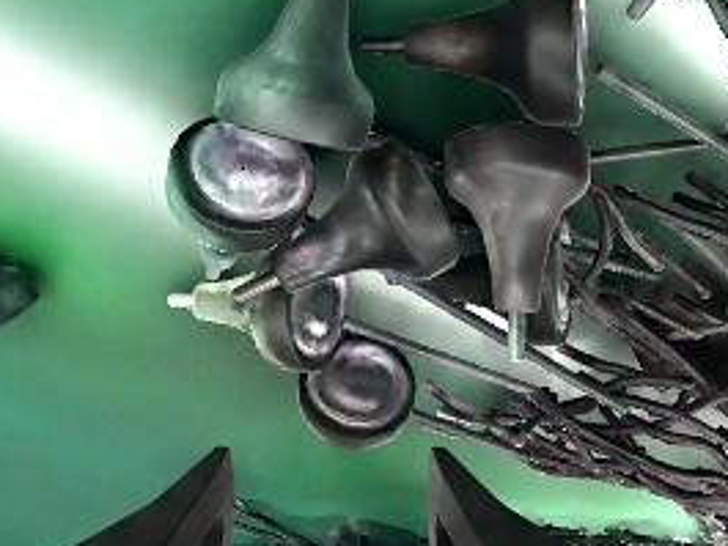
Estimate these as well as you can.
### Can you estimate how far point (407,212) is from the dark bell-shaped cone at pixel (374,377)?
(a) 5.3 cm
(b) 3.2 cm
a

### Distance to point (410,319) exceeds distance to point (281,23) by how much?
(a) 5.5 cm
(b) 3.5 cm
a

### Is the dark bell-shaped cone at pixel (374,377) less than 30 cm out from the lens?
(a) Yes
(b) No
a

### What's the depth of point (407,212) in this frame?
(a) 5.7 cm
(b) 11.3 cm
b

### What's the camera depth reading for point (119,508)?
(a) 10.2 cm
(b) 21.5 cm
b

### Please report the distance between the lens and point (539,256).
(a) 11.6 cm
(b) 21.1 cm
a

